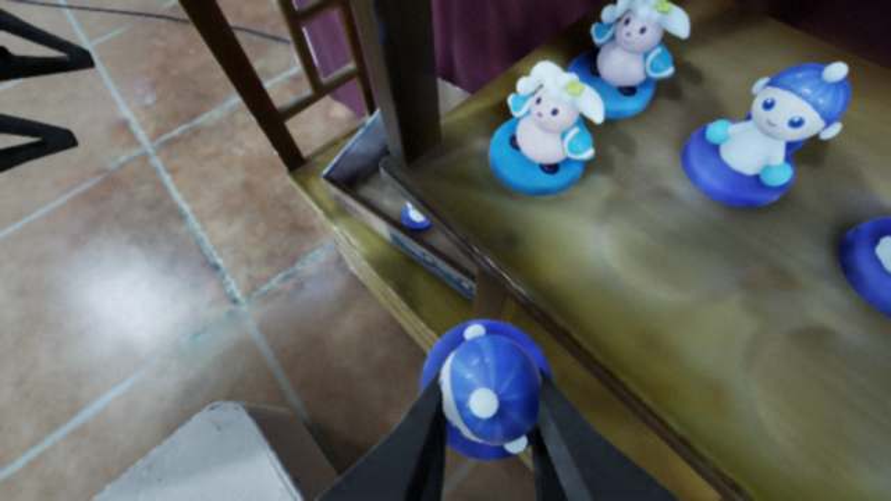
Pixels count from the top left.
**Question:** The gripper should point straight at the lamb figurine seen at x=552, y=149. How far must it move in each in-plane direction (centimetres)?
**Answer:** Right 2.6 cm / up 5.4 cm

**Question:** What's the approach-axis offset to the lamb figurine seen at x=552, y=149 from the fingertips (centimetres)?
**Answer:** 8.2 cm

